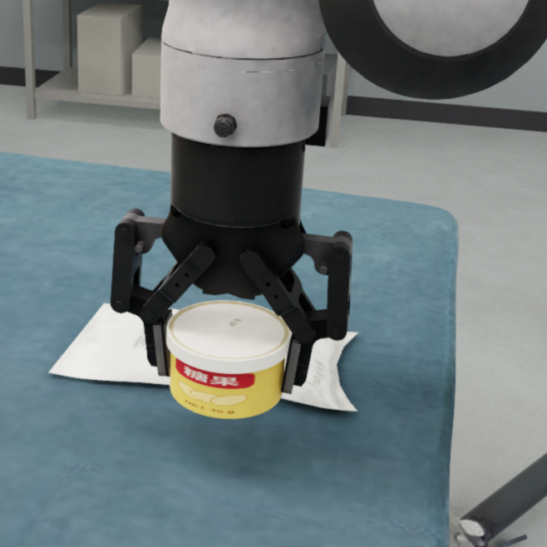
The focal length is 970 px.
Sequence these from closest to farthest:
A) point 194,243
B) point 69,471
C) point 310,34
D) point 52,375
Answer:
point 310,34, point 194,243, point 69,471, point 52,375

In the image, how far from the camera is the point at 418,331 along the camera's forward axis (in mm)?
793

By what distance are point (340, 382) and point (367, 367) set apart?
0.109 feet

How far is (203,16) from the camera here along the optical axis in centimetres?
47.5

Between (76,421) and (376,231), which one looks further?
(376,231)

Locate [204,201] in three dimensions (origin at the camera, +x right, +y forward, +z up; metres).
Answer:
(-0.037, 0.518, 0.039)

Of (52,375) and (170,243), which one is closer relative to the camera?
(170,243)

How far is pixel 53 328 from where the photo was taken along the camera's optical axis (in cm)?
75.7

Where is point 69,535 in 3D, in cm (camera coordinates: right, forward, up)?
(-11.5, 54.6, -14.7)

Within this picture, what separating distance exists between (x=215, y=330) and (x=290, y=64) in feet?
0.584

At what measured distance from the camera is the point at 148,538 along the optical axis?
549mm

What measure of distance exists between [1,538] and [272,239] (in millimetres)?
226

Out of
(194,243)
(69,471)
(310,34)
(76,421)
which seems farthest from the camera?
(76,421)

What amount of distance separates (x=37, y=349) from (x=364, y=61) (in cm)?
41.2

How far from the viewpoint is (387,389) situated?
2.329ft

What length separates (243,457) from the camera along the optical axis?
624mm

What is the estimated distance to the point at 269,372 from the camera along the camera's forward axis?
57.4cm

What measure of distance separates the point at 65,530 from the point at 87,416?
4.47 inches

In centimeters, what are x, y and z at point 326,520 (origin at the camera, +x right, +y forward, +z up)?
(3.0, 57.5, -14.4)

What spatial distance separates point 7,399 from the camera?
0.664 m

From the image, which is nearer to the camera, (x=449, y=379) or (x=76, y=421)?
(x=76, y=421)

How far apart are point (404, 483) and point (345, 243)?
16.4 cm

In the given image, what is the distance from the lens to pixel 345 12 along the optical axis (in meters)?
0.395
